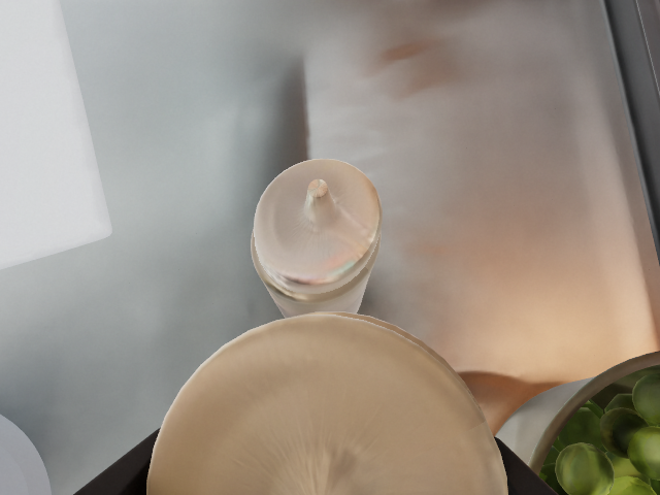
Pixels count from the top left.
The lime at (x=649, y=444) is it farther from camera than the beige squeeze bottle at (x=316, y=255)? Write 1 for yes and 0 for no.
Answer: 1
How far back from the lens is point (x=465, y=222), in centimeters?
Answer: ~37.0 cm
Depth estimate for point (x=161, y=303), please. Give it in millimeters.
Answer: ~357 mm
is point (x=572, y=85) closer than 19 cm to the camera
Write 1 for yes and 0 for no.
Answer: 0
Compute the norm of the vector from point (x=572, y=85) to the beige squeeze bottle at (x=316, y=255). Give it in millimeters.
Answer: ~279 mm
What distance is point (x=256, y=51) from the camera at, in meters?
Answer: ~0.401 m
